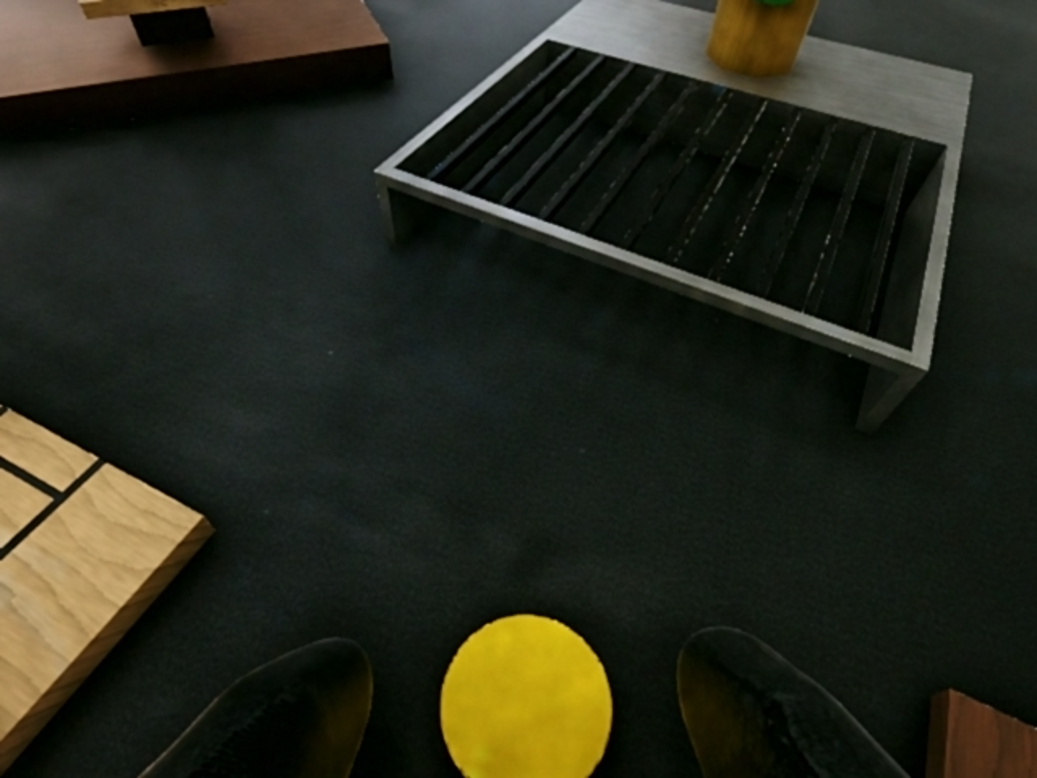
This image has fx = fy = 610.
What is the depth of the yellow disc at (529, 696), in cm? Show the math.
Physical size ~ 3.0 cm
Edges: (440, 696), (610, 696)
Apparent size = 610 - 440 = 170 px
Depth = focal length * physical size / apparent size = 610 * 3.0 / 170 = 10.8 cm
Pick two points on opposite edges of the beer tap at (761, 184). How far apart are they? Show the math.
Physical size ~ 14.6 cm
Edges: (489, 77), (944, 257)
Apparent size = sqrt((944 - 489)**2 + (257 - 77)**2) = 489 px
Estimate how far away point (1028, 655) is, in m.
0.12
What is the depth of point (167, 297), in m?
0.17
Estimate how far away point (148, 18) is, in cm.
22.4
